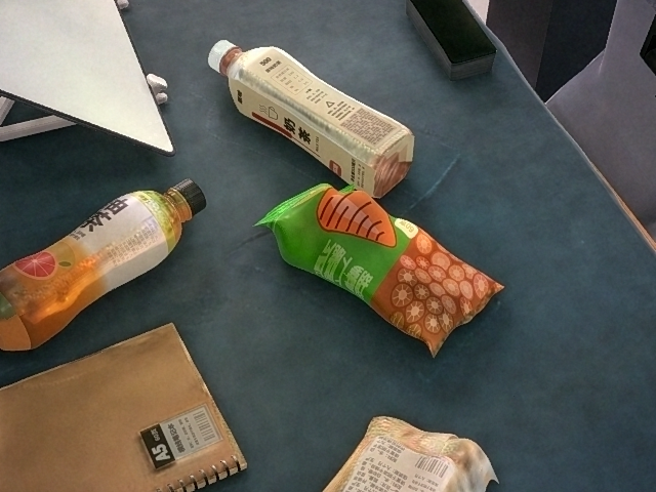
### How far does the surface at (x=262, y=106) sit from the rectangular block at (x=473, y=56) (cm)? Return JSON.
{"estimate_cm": 21.5}

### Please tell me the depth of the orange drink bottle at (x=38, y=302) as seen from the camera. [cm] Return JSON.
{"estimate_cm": 108.5}

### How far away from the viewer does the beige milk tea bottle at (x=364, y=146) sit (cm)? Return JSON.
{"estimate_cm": 119.8}

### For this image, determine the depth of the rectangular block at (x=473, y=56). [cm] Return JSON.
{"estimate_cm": 131.8}

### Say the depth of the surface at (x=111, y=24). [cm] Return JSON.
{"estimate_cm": 131.7}

